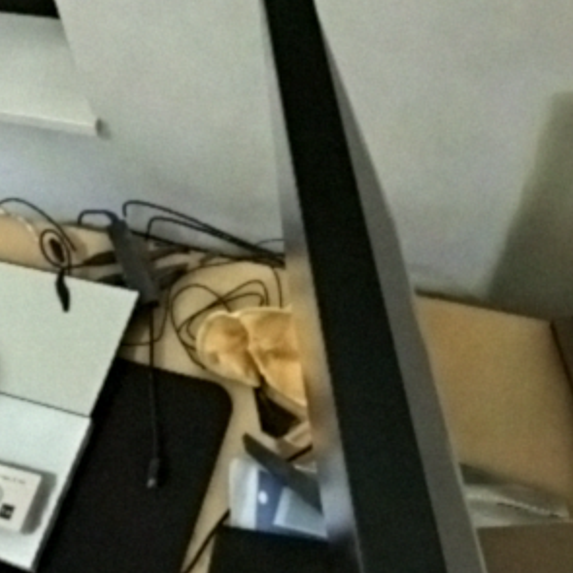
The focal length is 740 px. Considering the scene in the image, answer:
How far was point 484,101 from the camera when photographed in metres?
0.717

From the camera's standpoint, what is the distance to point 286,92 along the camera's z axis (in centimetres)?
30.3

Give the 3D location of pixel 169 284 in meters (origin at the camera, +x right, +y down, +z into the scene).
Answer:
(-0.119, -0.002, 0.736)

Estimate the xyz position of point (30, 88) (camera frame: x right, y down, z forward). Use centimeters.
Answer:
(-31.4, -24.1, 87.9)

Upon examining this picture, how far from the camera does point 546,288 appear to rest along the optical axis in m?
0.935

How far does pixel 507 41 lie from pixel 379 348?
0.498m

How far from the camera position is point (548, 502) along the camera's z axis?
0.625 meters

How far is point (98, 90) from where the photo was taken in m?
0.815

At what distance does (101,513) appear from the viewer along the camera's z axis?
2.044 feet

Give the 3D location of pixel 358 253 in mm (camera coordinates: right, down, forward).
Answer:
(23, -11, 259)

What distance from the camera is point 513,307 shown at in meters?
0.986

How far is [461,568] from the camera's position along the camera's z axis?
242 millimetres

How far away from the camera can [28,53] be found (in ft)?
2.992
